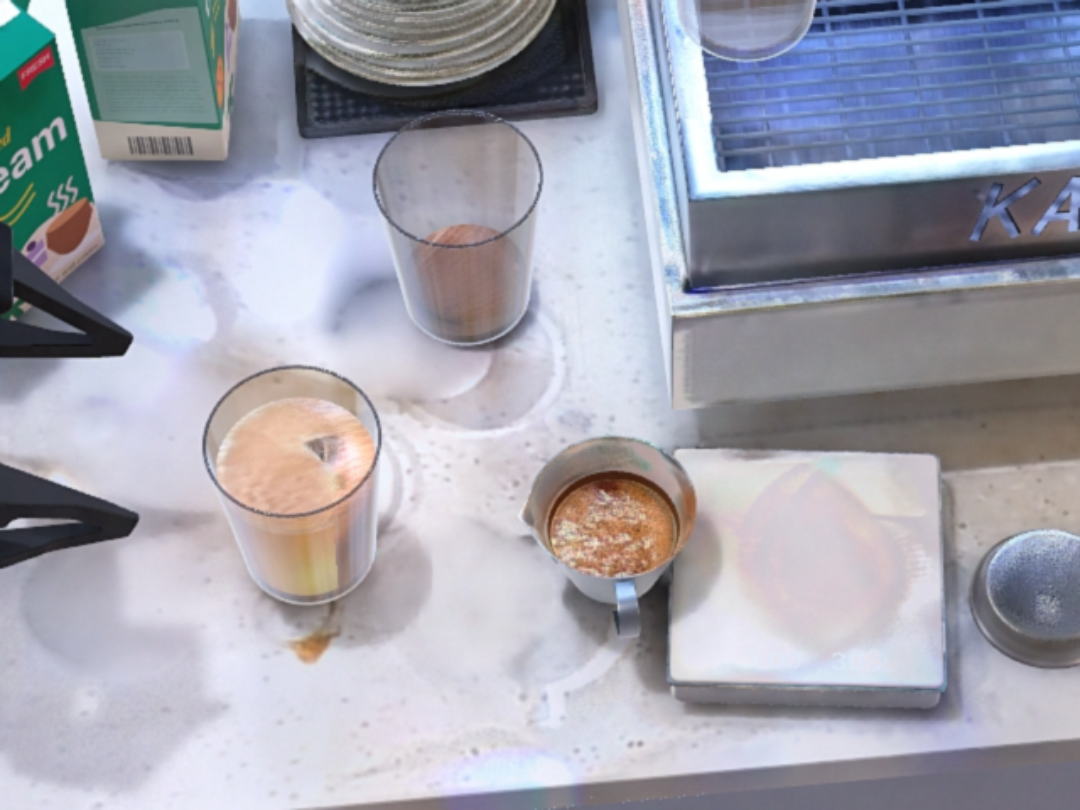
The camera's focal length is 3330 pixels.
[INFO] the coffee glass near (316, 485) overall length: 0.1 meters
